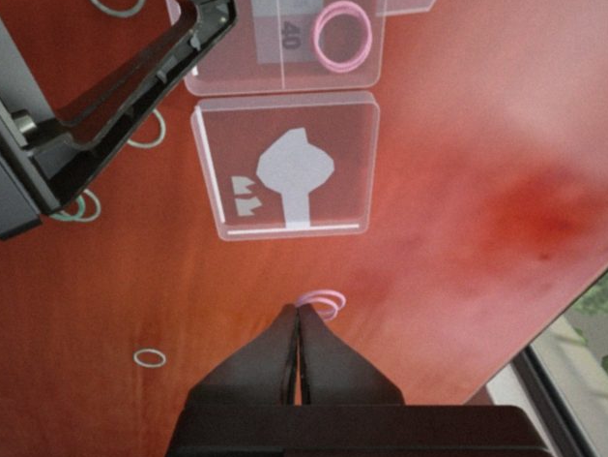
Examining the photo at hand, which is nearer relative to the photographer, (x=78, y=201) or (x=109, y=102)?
(x=109, y=102)

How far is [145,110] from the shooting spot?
105 millimetres

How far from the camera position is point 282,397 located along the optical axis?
8.3cm

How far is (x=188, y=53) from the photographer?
0.374 feet

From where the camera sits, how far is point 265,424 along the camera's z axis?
70mm

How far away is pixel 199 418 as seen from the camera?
7.1cm

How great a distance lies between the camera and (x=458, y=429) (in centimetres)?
6.9

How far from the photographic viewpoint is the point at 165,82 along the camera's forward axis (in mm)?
110

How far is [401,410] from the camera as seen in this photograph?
0.073 meters

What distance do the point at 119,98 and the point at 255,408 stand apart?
8.4 centimetres

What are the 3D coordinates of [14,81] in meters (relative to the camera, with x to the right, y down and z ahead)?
(-0.066, -0.033, 0.088)

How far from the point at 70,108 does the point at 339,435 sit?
0.112 metres

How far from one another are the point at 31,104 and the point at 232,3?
6.1 cm

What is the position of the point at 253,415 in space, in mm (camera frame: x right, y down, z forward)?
(-9, 35, 71)

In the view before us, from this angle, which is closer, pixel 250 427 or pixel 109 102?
pixel 250 427
